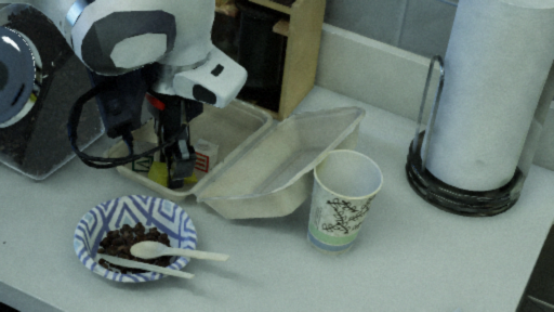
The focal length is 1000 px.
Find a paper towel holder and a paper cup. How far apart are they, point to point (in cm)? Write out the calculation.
Paper towel holder: pixel (411, 161), depth ≈ 140.1 cm
Paper cup: pixel (358, 186), depth ≈ 129.1 cm
Difference in the image plane ≈ 8.9 cm
Depth difference = 140.1 - 129.1 = 11.0 cm
Straight-line distance = sqrt(difference in the image plane^2 + depth difference^2) = sqrt(8.9^2 + 11.0^2) = 14.1 cm
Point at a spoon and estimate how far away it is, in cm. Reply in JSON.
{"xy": [144, 251], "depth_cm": 124.7}
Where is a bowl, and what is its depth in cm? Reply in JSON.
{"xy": [177, 221], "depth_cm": 127.3}
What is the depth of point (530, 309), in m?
1.483
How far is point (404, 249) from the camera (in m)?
1.312
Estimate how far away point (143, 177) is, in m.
1.323
